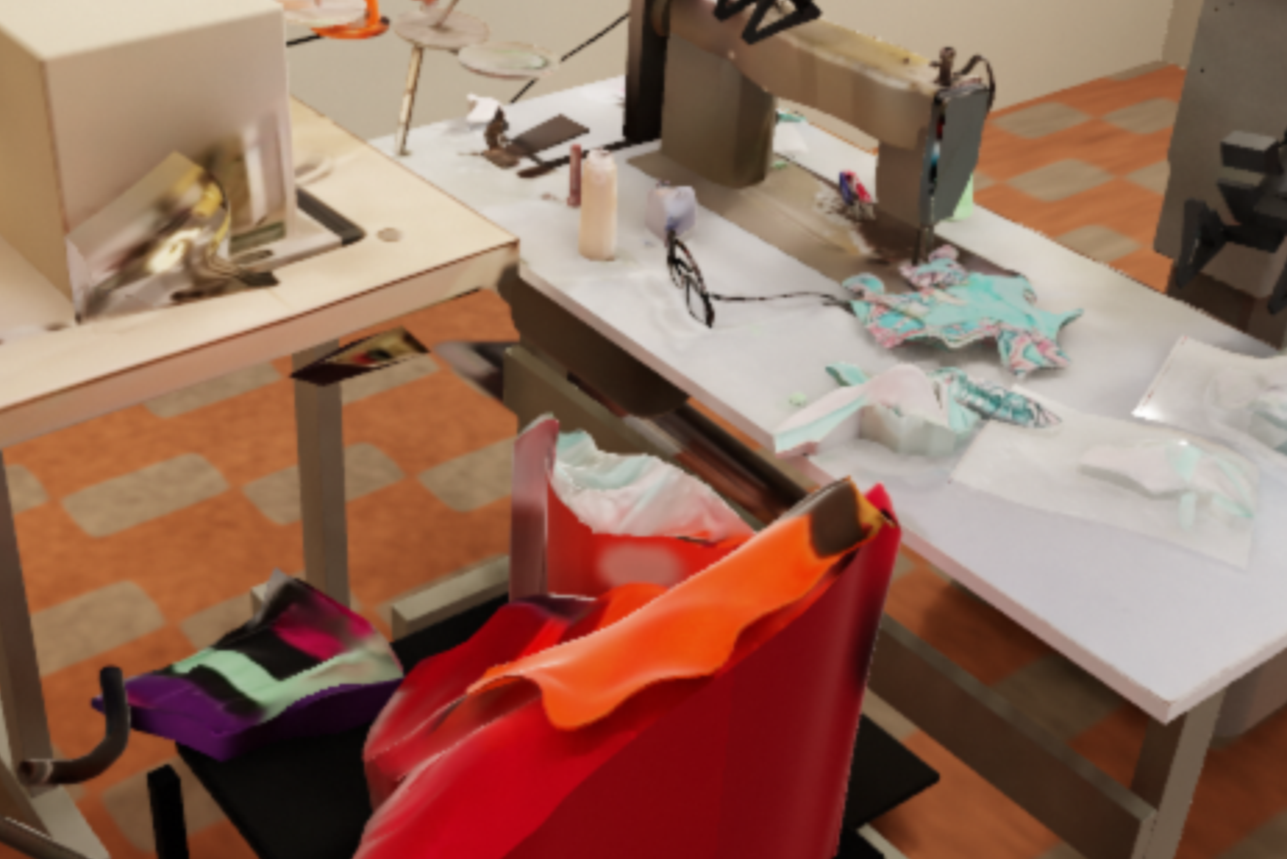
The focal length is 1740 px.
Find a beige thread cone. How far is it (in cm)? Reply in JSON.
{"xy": [590, 221], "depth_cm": 185.0}
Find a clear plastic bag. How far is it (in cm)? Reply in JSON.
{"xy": [1204, 498], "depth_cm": 149.3}
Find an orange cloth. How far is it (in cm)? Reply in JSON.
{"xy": [785, 565], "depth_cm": 131.4}
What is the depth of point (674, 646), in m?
1.258
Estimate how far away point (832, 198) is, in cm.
202.1
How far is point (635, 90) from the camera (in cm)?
209.8
